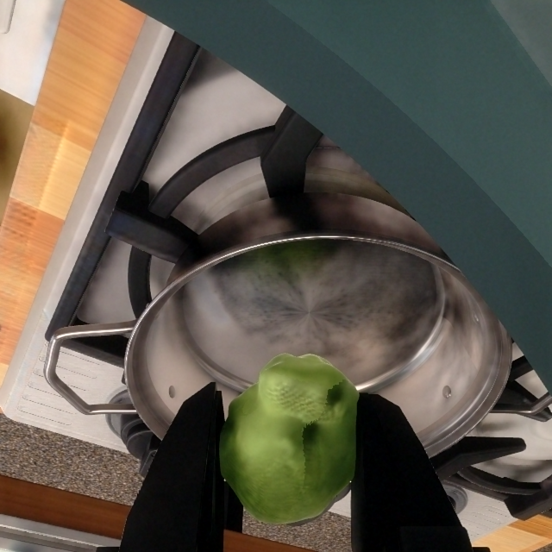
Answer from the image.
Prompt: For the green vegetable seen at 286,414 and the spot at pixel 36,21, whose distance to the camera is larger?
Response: spot at pixel 36,21

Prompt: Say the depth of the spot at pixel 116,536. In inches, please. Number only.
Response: 12.9

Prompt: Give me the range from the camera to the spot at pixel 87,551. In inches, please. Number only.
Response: 12.3

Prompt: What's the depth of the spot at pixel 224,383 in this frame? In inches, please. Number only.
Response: 6.4

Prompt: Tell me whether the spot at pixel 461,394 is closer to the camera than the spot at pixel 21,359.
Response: Yes

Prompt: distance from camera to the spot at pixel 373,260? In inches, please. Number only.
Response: 5.2

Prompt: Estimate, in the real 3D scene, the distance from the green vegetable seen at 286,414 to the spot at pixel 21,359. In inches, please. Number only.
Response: 5.5

